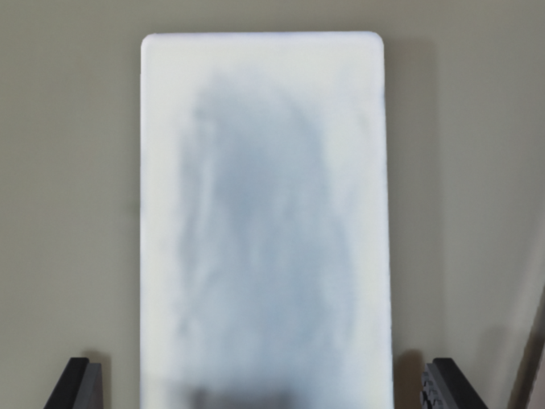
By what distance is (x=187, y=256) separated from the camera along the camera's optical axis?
7.46 inches

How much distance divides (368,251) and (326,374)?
3.0 cm

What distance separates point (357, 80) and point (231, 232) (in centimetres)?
4.7

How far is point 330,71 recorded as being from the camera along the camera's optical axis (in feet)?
0.64

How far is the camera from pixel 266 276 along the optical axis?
190 mm

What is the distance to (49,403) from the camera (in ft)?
0.54

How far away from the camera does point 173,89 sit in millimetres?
192

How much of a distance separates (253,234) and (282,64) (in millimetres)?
41

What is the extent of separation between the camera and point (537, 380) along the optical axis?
20.6 centimetres

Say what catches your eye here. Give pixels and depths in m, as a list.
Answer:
- white rectangular block (231, 126): 0.192 m

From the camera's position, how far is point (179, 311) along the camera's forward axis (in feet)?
0.62

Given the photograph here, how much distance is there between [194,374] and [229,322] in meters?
0.01

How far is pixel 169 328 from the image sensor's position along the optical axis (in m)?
0.19

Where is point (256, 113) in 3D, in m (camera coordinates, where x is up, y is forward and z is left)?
(0.022, 0.193, 0.004)

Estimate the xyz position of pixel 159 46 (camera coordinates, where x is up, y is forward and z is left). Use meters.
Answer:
(0.038, 0.193, 0.027)
